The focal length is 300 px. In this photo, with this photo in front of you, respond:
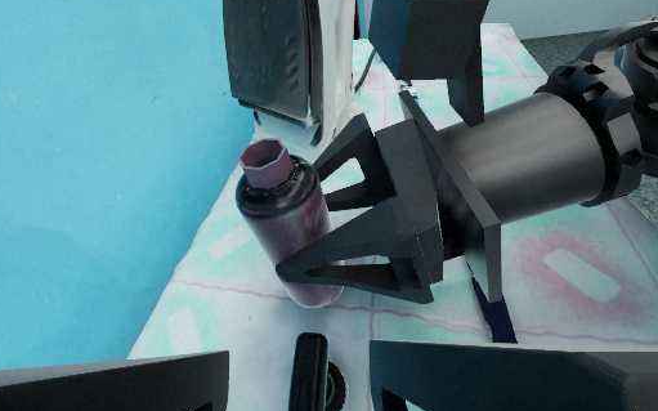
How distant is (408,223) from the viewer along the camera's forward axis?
4.76 inches

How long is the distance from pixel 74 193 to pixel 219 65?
0.240 metres

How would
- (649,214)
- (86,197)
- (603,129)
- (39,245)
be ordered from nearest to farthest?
(603,129), (39,245), (86,197), (649,214)

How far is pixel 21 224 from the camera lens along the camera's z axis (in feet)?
0.567

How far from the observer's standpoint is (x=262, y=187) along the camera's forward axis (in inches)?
5.39

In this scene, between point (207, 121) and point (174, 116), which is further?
point (207, 121)

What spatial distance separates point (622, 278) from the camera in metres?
0.210

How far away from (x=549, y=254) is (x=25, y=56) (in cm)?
36.8

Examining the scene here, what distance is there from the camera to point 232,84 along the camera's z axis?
308 millimetres

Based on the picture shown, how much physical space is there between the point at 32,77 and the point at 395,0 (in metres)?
0.224

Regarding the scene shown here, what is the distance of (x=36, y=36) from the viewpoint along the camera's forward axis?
0.546 feet

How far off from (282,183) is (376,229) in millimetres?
47

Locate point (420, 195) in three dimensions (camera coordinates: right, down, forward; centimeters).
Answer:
(3.7, -0.6, 13.0)

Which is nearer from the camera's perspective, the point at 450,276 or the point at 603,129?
the point at 603,129

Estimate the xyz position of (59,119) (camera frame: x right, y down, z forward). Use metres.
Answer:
(-0.185, -0.060, 0.186)

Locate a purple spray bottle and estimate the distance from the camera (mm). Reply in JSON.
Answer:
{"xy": [281, 181], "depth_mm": 137}

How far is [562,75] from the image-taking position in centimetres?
13.8

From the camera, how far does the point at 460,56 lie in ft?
0.299
